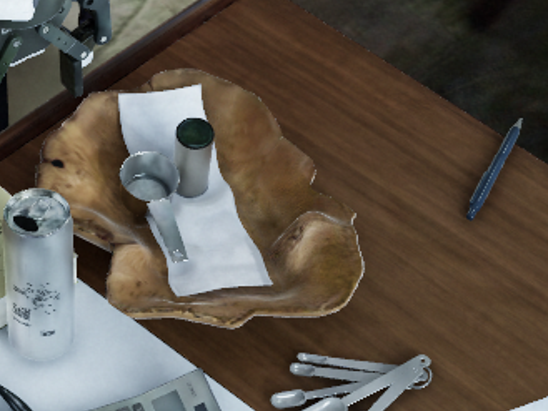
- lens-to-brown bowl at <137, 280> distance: 1.86 m
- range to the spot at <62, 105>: 2.05 m
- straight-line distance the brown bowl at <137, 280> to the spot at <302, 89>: 0.32 m
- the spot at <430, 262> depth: 1.94 m
